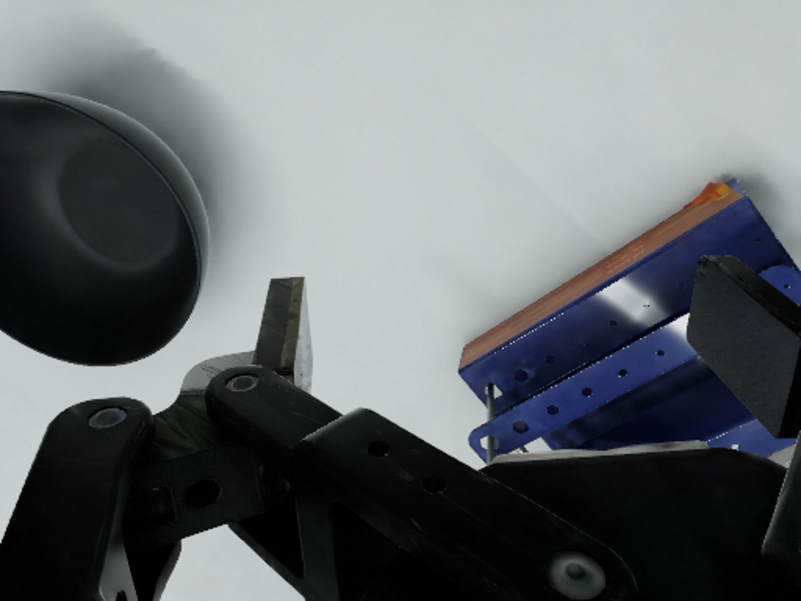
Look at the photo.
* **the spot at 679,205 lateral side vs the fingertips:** Right
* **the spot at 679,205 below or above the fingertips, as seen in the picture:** Above
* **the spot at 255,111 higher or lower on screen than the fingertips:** Higher
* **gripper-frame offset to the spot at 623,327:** 122 mm to the right / 124 mm down / 189 mm forward
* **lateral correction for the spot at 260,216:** Left
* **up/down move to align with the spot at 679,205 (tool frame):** 60 mm down
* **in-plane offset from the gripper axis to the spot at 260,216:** 87 mm to the left / 85 mm down
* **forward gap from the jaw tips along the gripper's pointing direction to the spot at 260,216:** 284 mm
